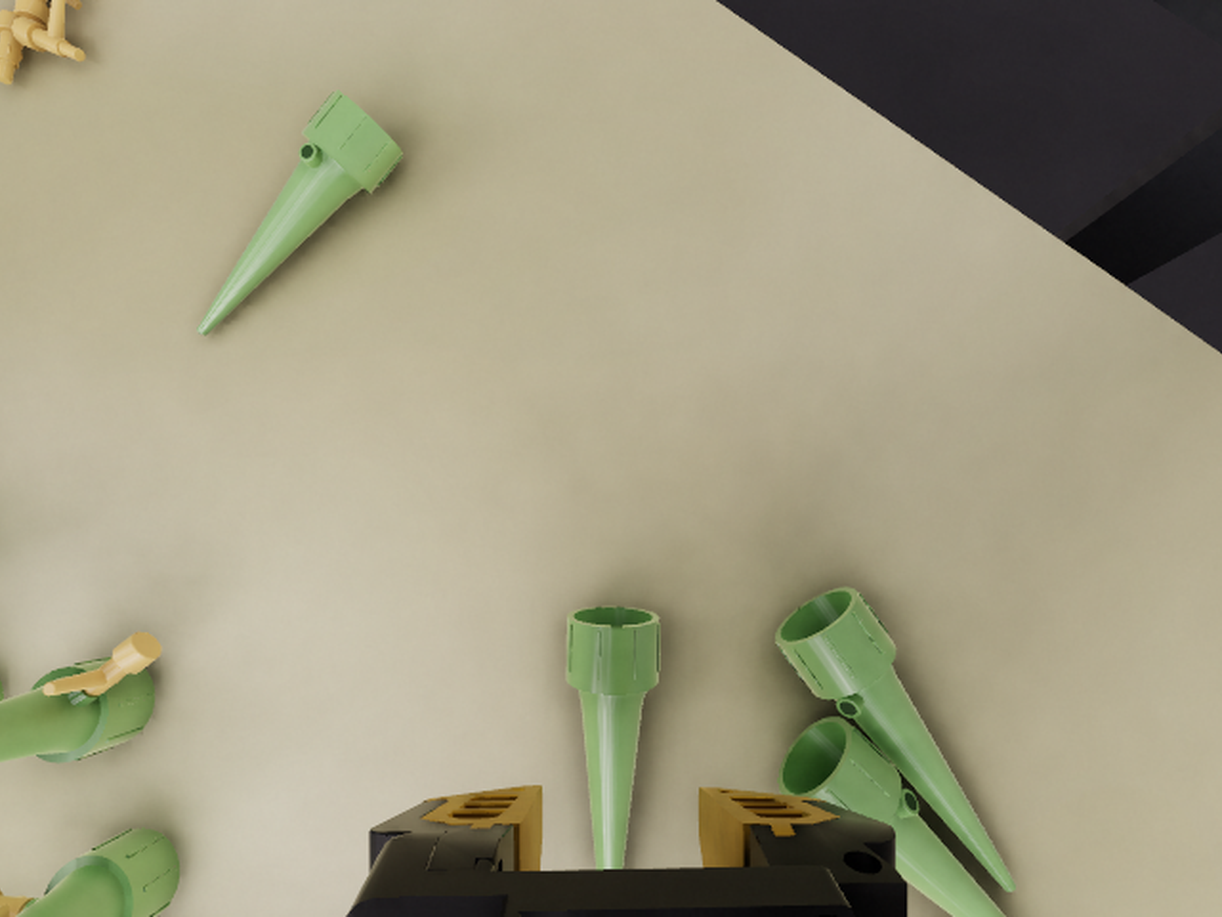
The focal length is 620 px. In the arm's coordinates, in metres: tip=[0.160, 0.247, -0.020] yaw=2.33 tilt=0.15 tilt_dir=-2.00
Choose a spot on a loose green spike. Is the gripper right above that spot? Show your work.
Loose green spike: at (850, 665)
Going straight down, the gripper lands at: (622, 784)
Offset right in the image ≈ 0.068 m
Offset up in the image ≈ 0.038 m
Image right, in the arm's axes = (cos(yaw), sin(yaw)) = (cos(2.33), sin(2.33)) = (-0.688, 0.725)
Image up, in the arm's axes = (-sin(yaw), cos(yaw)) = (-0.725, -0.688)
Move = offset right · image right + offset up · image up = 0.068 · (-0.688, 0.725) + 0.038 · (-0.725, -0.688) = (-0.074, 0.023) m
Target = tip + move = (0.160, 0.247) + (-0.074, 0.023) = (0.086, 0.270) m
Distance to move = √((-0.074)² + 0.023²) = 0.077 m
Lined up (within 0.02 m)? 0.077 ≥ 0.02, so no
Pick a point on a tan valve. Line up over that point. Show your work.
Tan valve: at (12, 52)
Going straight down, the gripper lands at: (622, 784)
Offset right in the image ≈ -0.255 m
Offset up in the image ≈ 0.278 m
Image right, in the arm's axes = (cos(yaw), sin(yaw)) = (cos(2.33), sin(2.33)) = (-0.688, 0.725)
Image up, in the arm's axes = (-sin(yaw), cos(yaw)) = (-0.725, -0.688)
Move = offset right · image right + offset up · image up = -0.255 · (-0.688, 0.725) + 0.278 · (-0.725, -0.688) = (-0.026, -0.376) m
Target = tip + move = (0.160, 0.247) + (-0.026, -0.376) = (0.134, -0.129) m
Distance to move = √((-0.026)² + (-0.376)²) = 0.377 m
Already lined up (within 0.02 m)? 0.377 ≥ 0.02, so no
